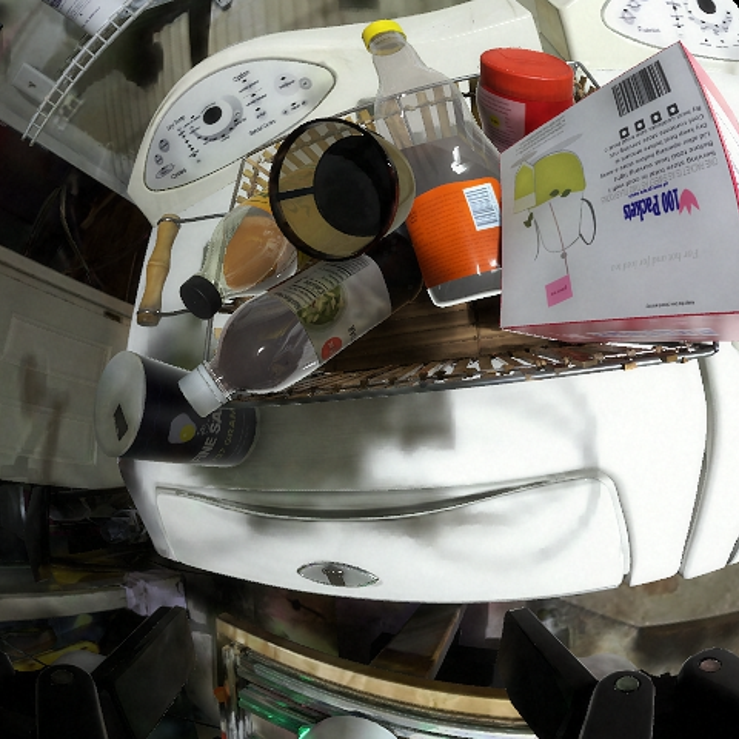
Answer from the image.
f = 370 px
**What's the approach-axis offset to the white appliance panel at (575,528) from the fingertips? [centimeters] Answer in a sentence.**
The axial distance from the jaws to the white appliance panel at (575,528) is 15.1cm.

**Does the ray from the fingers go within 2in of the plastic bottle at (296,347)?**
Nope

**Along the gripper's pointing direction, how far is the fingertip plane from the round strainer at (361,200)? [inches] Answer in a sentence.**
For the fingertips to be even with the round strainer at (361,200), the arm must advance 5.2in.

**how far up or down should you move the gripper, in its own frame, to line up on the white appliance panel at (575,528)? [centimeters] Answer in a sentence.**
For the arm to point straight at the white appliance panel at (575,528), its up/down shift in the gripper frame is 3.7cm down.

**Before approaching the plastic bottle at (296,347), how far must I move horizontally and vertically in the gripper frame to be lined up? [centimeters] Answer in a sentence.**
To line the gripper up with the plastic bottle at (296,347) in its own frame, it should move 3.2cm left and 10.2cm up.

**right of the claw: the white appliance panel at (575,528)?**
Yep

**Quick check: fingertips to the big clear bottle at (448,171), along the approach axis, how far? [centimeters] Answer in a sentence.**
The gripper's remaining advance to be level with the big clear bottle at (448,171) is 9.9cm.

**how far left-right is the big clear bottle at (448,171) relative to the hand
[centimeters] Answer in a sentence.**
To line the gripper up with the big clear bottle at (448,171), it needs to move 6.6cm right.

